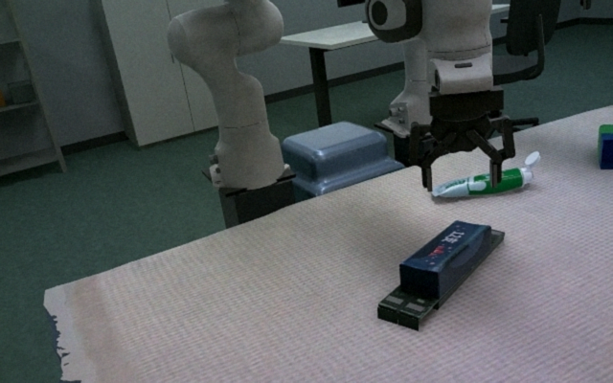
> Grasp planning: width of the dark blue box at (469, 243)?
The width across the dark blue box at (469, 243) works out to 6.8 cm.
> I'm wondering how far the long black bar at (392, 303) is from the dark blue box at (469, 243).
The direct distance between the dark blue box at (469, 243) and the long black bar at (392, 303) works out to 14.5 cm.
